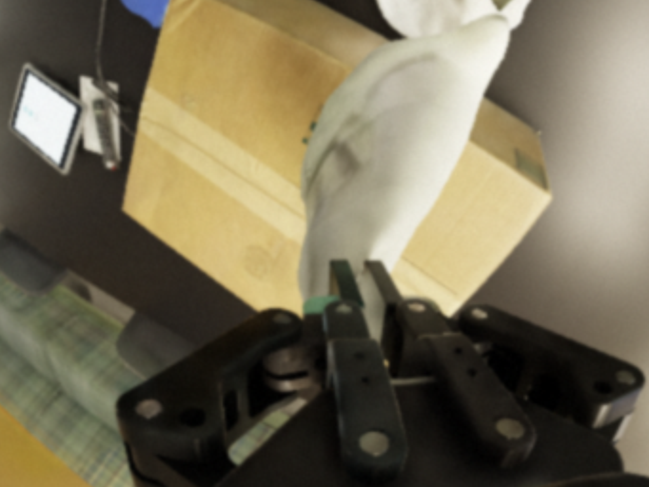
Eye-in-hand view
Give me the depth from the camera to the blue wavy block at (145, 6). approx. 0.686 m
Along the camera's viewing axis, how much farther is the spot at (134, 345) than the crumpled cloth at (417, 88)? approx. 1.002 m
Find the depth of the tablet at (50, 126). approx. 0.924 m
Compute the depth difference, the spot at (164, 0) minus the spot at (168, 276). approx. -0.431 m
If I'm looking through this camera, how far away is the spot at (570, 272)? approx. 0.692 m
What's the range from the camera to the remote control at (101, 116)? approx. 0.897 m
